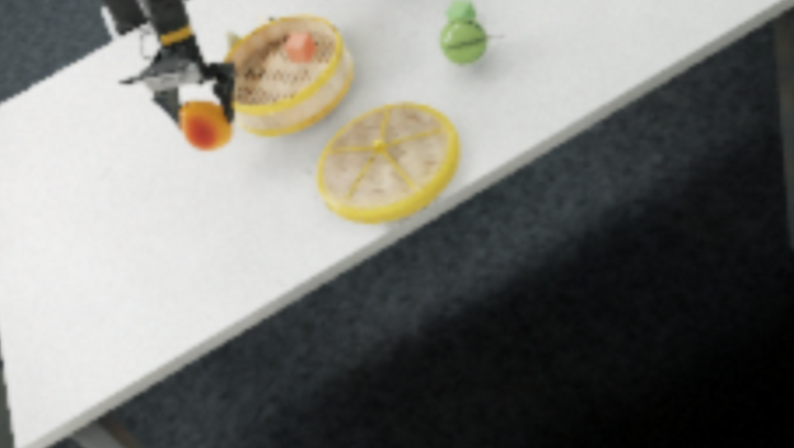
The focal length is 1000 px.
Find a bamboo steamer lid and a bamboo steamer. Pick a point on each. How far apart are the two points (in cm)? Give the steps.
Bamboo steamer lid: pixel (410, 145), depth ≈ 145.3 cm
Bamboo steamer: pixel (292, 106), depth ≈ 156.6 cm
Offset in the image plane ≈ 19.0 cm
Depth offset = 156.6 - 145.3 = 11.3 cm
Straight-line distance = sqrt(offset in the image plane^2 + depth offset^2) = sqrt(19.0^2 + 11.3^2) = 22.1 cm
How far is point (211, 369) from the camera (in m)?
2.296
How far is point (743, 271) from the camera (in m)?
2.006
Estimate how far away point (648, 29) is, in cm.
148.8
